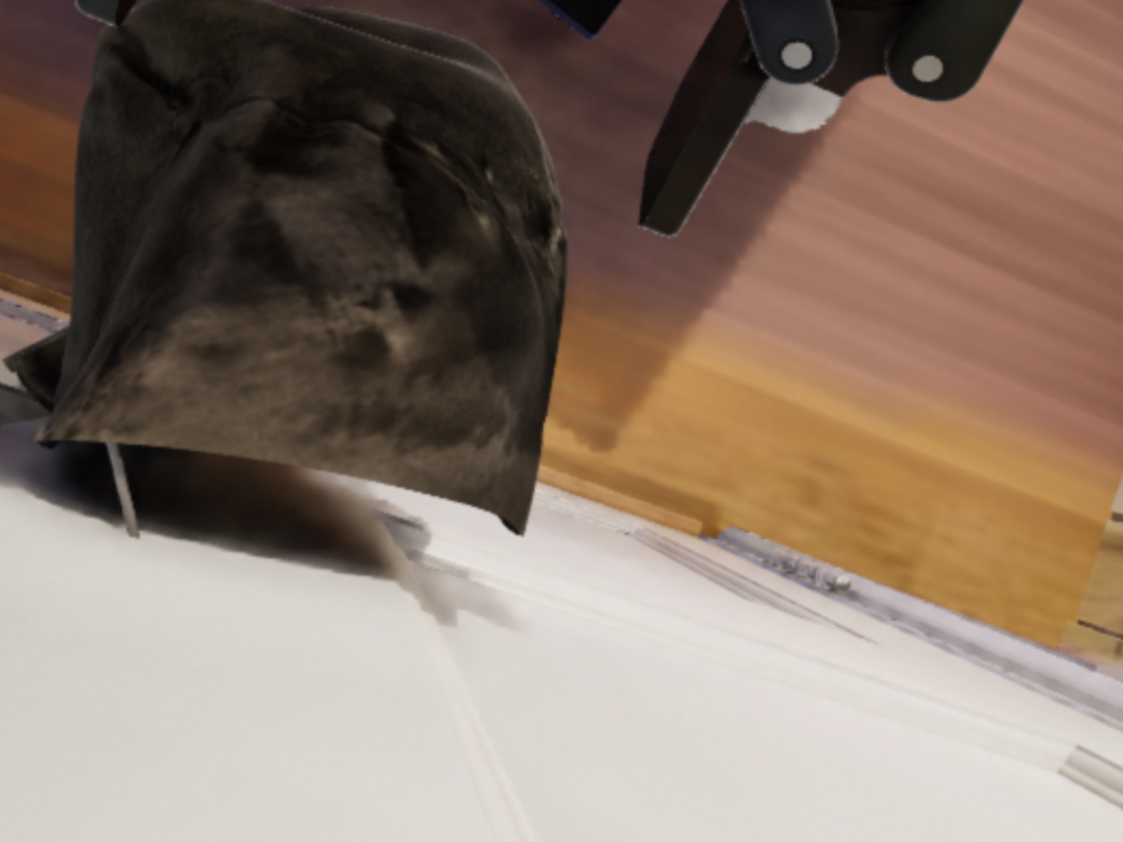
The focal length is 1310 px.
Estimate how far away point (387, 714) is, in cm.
16.7
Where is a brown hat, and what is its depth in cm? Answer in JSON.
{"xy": [402, 297], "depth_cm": 23.3}
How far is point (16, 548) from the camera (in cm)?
18.5
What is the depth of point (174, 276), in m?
0.216
